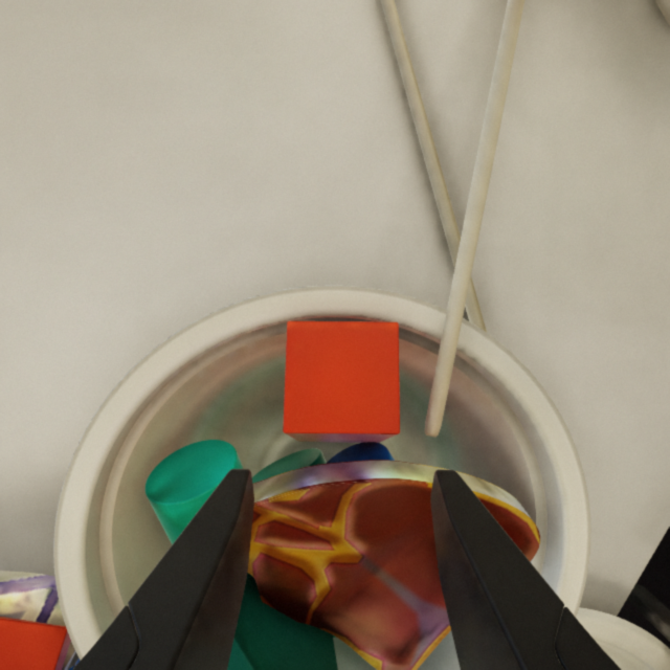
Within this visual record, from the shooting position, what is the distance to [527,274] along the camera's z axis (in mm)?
206

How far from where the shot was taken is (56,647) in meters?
0.160

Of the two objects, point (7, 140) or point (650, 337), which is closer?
point (7, 140)

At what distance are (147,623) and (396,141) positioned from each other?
175 millimetres

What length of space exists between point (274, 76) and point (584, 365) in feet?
0.544

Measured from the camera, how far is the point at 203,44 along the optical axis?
0.613 feet

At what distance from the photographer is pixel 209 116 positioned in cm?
19.0

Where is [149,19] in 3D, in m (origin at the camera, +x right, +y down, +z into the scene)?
(-0.066, -0.113, 0.184)

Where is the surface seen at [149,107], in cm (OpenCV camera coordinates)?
(-6.8, -8.3, 18.8)

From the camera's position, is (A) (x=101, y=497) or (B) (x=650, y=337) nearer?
(A) (x=101, y=497)

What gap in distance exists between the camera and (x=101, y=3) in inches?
7.19

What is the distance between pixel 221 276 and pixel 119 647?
0.471ft

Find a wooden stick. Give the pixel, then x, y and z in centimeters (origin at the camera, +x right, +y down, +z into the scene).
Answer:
(439, 176), at (3.9, -5.9, 19.3)

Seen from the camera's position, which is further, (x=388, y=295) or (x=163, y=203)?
(x=163, y=203)

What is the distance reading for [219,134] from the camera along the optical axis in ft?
0.626

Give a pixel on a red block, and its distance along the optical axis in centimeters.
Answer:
[337,357], 13.2 centimeters

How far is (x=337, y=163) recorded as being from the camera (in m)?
0.195

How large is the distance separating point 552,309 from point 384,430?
0.115 m

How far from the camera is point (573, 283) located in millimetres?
207
